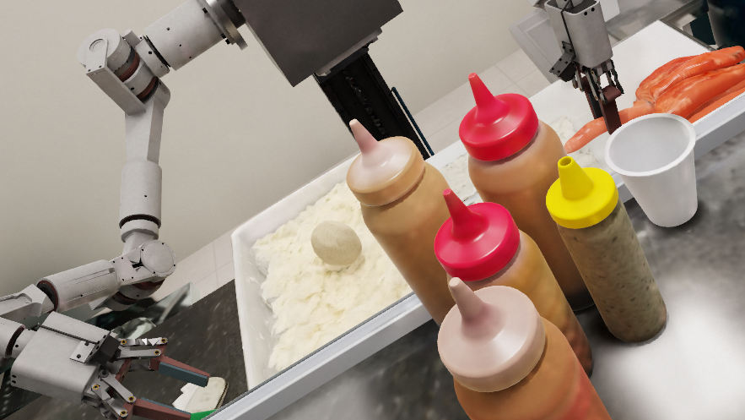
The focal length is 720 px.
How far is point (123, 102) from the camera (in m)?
1.304
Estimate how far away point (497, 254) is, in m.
0.446
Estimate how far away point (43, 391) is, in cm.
80.7
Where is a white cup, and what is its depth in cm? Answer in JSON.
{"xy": [655, 171], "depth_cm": 54.6}
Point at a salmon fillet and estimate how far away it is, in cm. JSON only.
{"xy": [586, 134], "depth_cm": 103.2}
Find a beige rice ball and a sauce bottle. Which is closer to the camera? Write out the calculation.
Beige rice ball: pixel (331, 246), depth ≈ 108.1 cm
Sauce bottle: pixel (609, 264), depth ≈ 47.9 cm
Comparison: 47.9 < 108.1
Answer: sauce bottle
